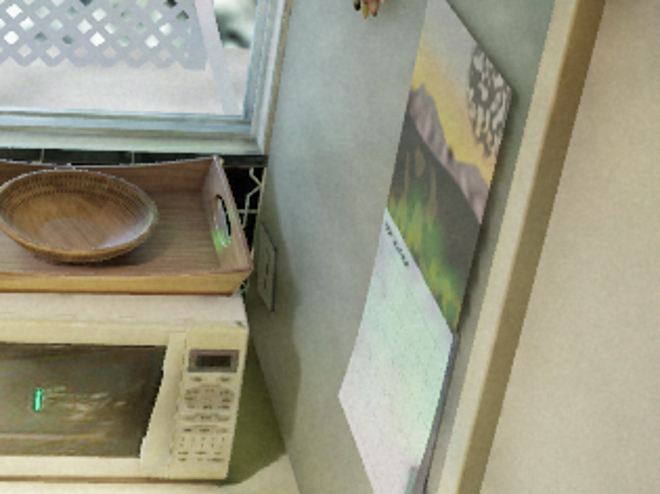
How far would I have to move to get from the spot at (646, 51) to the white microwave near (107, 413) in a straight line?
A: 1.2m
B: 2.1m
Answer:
A
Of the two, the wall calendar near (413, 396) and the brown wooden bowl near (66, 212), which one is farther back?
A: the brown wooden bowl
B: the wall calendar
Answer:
A
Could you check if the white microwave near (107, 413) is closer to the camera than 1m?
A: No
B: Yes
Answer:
A
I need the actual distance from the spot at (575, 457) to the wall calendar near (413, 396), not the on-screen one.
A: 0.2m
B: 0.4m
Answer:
B
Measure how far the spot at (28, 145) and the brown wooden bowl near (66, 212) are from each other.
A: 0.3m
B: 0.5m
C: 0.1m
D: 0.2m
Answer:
D
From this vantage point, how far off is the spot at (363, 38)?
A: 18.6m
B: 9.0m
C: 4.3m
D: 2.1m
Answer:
D
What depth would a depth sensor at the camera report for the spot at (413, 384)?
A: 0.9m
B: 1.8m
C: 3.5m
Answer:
B
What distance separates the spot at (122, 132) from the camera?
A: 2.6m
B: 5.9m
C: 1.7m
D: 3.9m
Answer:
A
